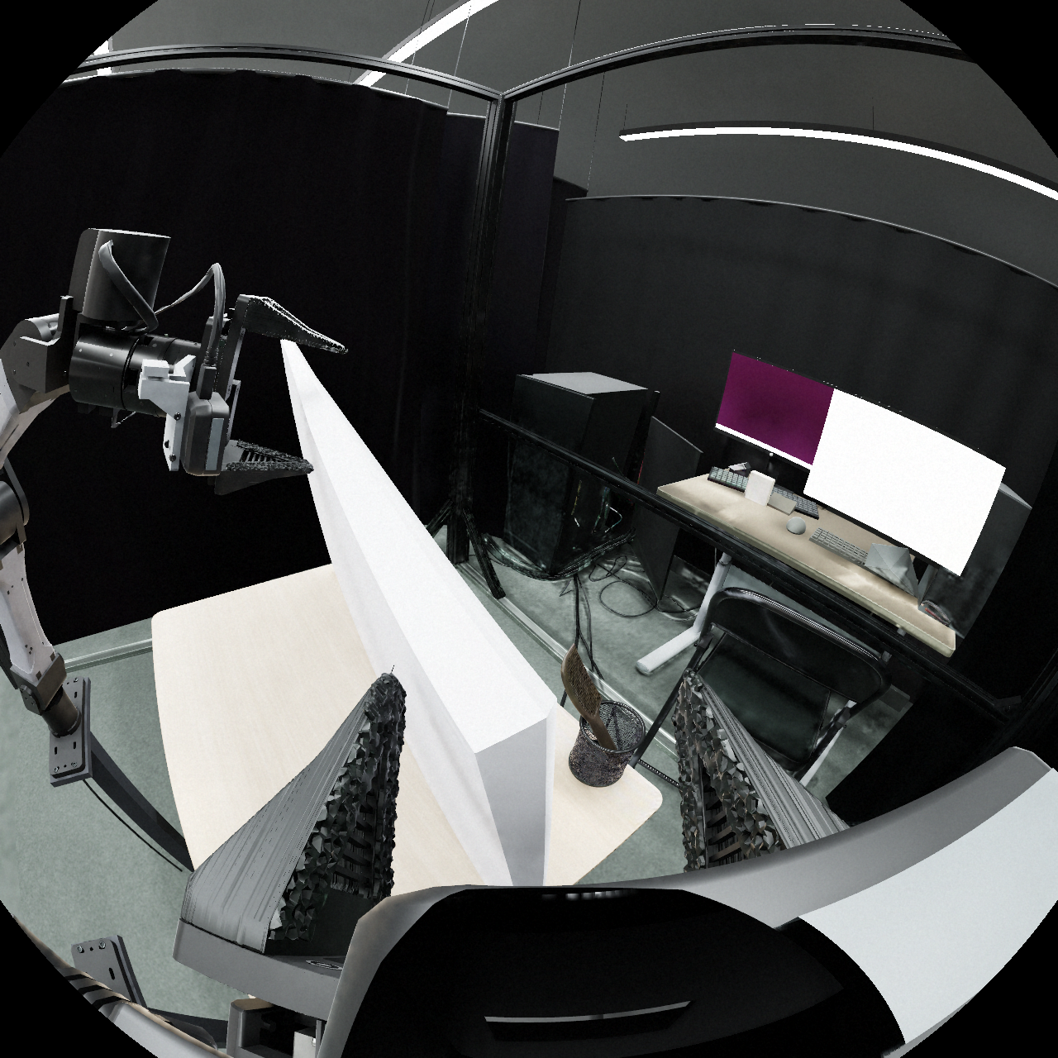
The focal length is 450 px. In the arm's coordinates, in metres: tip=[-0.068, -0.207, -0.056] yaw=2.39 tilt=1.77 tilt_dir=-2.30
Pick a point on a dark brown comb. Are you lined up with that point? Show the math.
Dark brown comb: pixel (577, 691)
Going straight down, the gripper lands at: (523, 759)
Offset right in the image ~ 0.100 m
Offset up in the image ~ 0.291 m
Image right, in the arm's axes = (cos(yaw), sin(yaw)) = (cos(2.39), sin(2.39)) = (-0.731, 0.683)
Image up, in the arm's axes = (-sin(yaw), cos(yaw)) = (-0.683, -0.731)
Move = offset right * image right + offset up * image up = 0.100 * (-0.731, 0.683) + 0.291 * (-0.683, -0.731) = (-0.272, -0.144) m
New position = tip + move = (-0.068, -0.207) + (-0.272, -0.144) = (-0.340, -0.351) m
Length of the move = sqrt((-0.272)**2 + (-0.144)**2) = 0.308 m
Lined up (within 0.02 m)? 0.308 >= 0.02, so no
